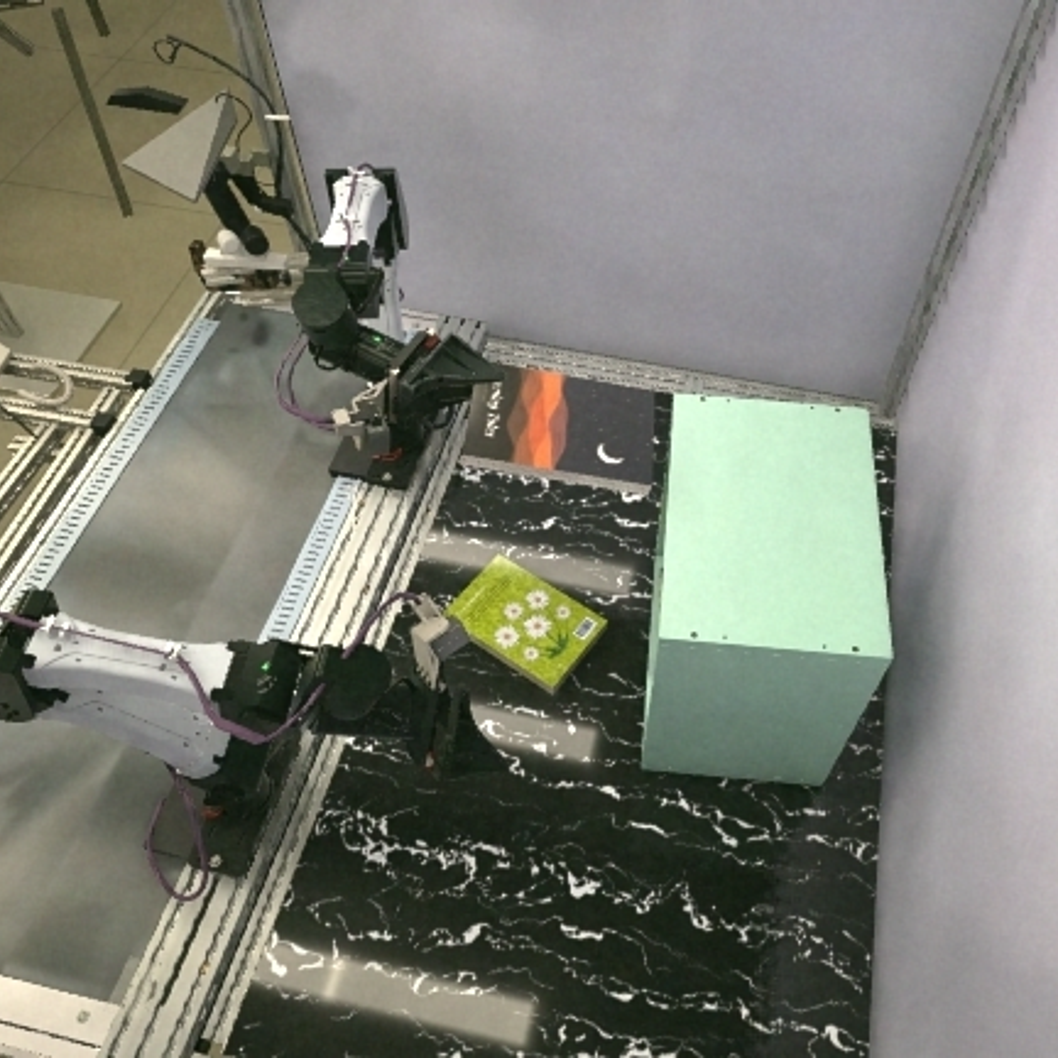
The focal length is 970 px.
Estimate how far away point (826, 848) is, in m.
1.22
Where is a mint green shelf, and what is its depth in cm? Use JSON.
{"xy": [799, 510], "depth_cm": 109.2}
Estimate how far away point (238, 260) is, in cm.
164.0
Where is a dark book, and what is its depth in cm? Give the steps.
Pixel: (593, 420)
Opposite edges: (470, 412), (653, 442)
Size in pixels = √((653 − 470)² + (442 − 412)²) = 185 px
True size ≈ 20.9 cm
Distance = focal length × true size / size in pixels = 970 × 20.9 / 185 = 109.6 cm
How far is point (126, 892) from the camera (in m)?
1.17
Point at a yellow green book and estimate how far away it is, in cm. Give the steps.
Pixel: (515, 620)
Opposite edges: (470, 584), (581, 658)
Size in pixels = √((581 − 470)² + (658 − 584)²) = 133 px
True size ≈ 20.1 cm
Distance = focal length × true size / size in pixels = 970 × 20.1 / 133 = 146.6 cm
